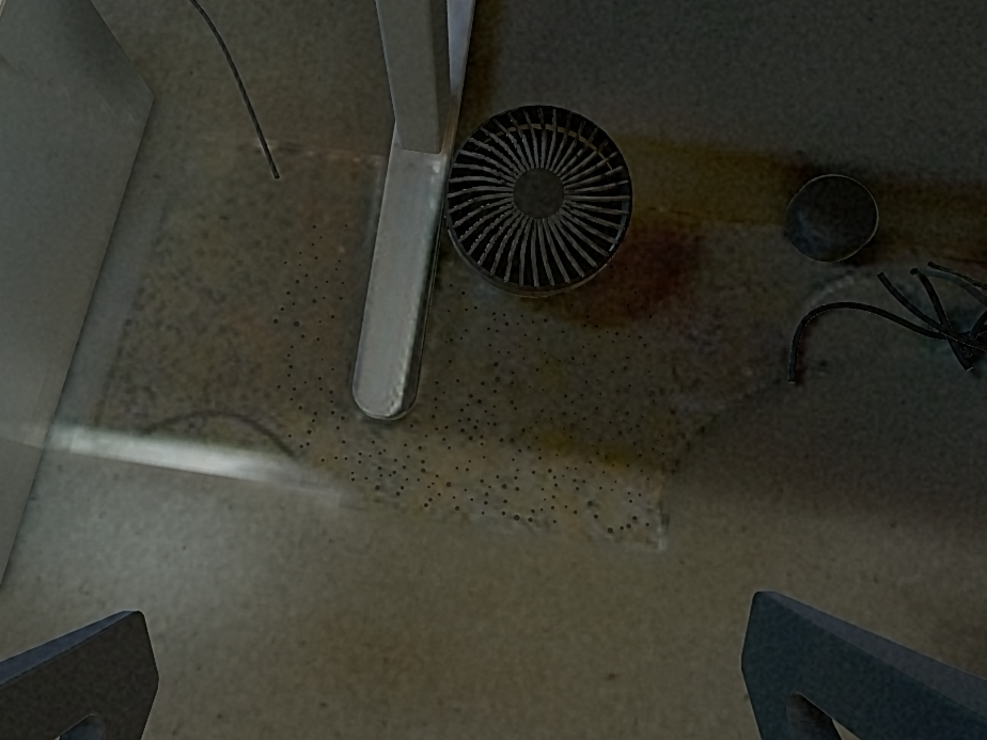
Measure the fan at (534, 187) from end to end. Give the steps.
Physical size ~ 21.3 cm
Edge pixels: (515, 107), (561, 292)
Size in the image = sqrt((561 - 515)**2 + (292 - 107)**2) = 191 px
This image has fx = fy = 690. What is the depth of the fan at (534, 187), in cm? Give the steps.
Distance from the camera = focal length * physical size / size in the image = 690 * 21.3 / 191 = 76.9 cm
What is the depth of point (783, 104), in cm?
86.8
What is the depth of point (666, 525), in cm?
77.8
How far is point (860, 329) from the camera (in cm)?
81.9
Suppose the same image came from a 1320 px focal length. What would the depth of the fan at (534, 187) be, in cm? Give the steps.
Distance from the camera = focal length * physical size / size in the image = 1320 * 21.3 / 191 = 147.2 cm
